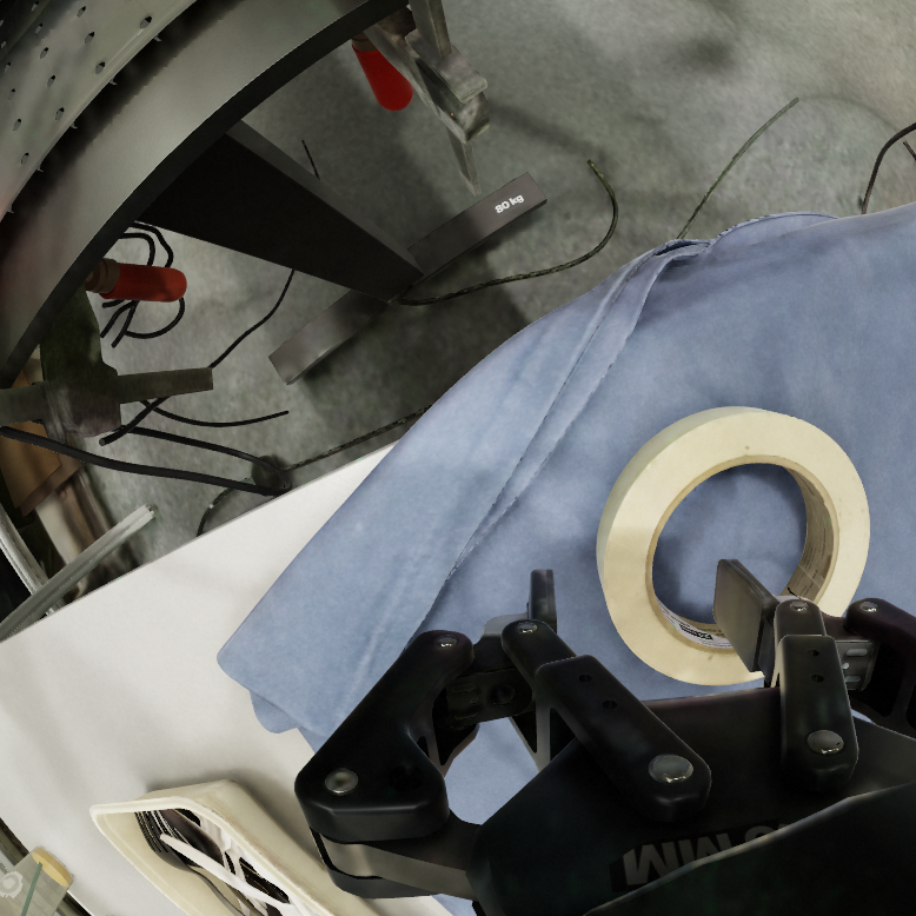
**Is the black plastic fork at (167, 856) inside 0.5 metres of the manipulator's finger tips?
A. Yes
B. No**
A

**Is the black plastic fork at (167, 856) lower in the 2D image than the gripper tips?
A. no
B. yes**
B

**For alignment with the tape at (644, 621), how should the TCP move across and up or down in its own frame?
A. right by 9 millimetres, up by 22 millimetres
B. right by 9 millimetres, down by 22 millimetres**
B

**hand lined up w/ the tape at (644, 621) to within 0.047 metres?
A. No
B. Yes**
B

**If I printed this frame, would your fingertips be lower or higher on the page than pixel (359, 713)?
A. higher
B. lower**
A

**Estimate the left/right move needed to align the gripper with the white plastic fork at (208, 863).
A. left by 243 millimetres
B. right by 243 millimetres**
A

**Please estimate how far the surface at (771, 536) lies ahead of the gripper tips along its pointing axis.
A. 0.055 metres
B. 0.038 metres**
B

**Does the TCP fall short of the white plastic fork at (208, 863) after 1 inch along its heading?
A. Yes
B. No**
B

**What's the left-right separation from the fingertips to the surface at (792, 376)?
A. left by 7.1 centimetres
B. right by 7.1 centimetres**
B

